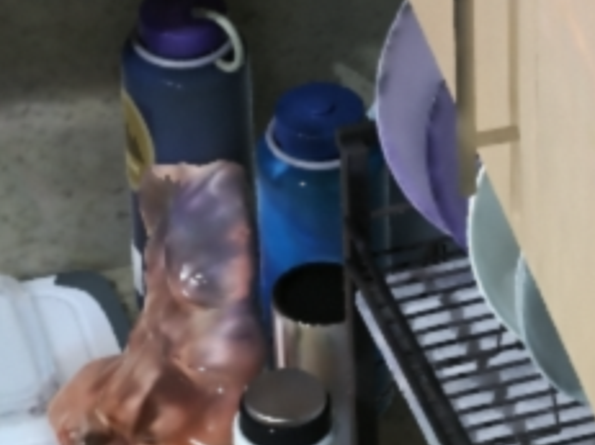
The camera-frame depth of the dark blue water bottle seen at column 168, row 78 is 14.9 ft.
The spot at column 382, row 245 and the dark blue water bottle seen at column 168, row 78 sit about 0.6 ft from each other.
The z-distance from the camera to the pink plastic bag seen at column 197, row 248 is 14.9 ft.
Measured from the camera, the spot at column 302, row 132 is 14.6 ft away.
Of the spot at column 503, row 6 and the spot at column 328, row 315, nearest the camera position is the spot at column 503, row 6.
